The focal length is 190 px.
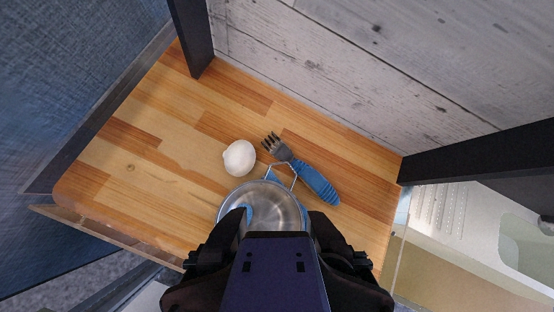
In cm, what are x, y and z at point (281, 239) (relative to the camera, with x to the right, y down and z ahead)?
(0.2, 3.2, 7.3)

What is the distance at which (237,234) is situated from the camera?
113 millimetres

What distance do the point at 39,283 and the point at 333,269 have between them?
1.546ft

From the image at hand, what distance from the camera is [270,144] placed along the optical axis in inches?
10.44

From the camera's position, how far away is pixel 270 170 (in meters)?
0.254

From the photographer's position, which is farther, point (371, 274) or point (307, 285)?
point (371, 274)

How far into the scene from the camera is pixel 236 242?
0.359 feet

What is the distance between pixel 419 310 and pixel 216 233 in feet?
1.410

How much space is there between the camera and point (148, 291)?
0.477 m

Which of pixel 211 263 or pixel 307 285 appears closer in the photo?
pixel 307 285

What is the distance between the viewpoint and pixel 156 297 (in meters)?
0.478

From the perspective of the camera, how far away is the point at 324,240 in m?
0.104

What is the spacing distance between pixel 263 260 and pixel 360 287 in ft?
0.156

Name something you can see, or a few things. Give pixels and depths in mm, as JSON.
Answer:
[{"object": "silver wok", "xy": [259, 193], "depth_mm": 240}, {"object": "white ovoid", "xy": [236, 162], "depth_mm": 217}, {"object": "fork", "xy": [306, 170], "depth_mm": 254}]

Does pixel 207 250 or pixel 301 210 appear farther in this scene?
pixel 301 210

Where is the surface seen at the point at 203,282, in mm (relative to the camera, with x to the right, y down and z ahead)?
(-31, 53, 80)

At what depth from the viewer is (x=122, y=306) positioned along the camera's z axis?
343 millimetres

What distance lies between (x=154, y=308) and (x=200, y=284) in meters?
0.575
